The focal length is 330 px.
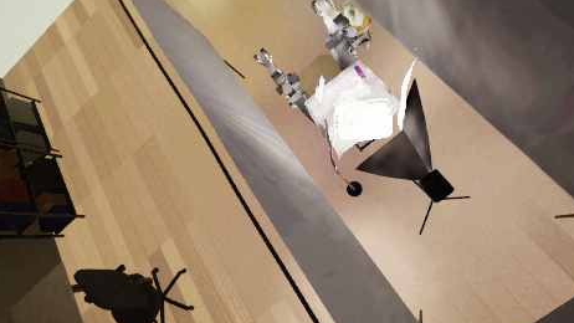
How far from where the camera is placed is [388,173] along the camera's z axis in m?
2.02

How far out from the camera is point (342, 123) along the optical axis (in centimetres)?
230.5

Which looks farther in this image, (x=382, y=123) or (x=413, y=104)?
(x=382, y=123)

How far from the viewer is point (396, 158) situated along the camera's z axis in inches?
80.80

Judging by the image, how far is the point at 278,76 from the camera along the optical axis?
6.757 feet

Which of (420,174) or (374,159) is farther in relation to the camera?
(374,159)

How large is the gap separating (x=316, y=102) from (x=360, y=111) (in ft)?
1.13

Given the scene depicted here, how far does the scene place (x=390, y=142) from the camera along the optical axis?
218.1cm

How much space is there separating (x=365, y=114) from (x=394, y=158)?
0.38 metres

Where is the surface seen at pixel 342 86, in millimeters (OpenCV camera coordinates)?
(399, -543, 2365)

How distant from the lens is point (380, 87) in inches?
88.80

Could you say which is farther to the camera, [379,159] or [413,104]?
[379,159]

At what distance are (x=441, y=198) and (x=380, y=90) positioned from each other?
2.988 ft

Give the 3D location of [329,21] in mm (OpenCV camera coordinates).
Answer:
(292, -952, 2223)

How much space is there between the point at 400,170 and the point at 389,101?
0.53m

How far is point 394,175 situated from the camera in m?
1.97

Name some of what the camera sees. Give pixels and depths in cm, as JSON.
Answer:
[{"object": "white storage box lid", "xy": [362, 117], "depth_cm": 226.0}]

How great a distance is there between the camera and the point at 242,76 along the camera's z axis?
359.7 centimetres
